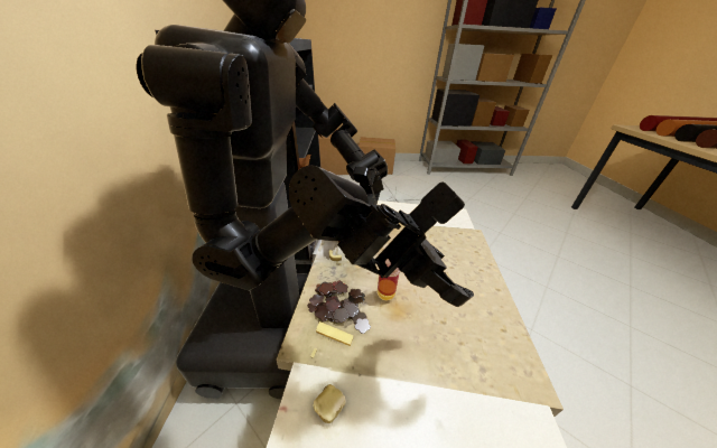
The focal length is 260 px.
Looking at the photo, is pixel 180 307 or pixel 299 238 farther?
pixel 180 307

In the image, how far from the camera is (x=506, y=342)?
65.3 centimetres

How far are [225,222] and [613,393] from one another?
166.9cm

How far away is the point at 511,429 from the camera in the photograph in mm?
502

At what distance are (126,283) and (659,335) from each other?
94.94 inches

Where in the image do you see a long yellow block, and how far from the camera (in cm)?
(340, 337), 63.3 cm

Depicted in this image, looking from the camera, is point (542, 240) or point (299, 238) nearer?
point (299, 238)

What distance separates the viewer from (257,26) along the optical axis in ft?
1.624

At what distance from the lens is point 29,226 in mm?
563

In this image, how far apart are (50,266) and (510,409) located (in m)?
1.067

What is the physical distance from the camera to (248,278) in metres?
0.460

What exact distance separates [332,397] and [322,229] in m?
0.370

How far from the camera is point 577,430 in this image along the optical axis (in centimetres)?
100.6

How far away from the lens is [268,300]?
936mm

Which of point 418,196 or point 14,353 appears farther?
point 418,196

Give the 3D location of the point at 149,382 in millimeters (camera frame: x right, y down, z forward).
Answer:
(-721, 547, 894)

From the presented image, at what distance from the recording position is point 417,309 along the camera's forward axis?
722mm

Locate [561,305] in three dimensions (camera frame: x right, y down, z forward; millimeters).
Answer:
(1183, 472, 1506)
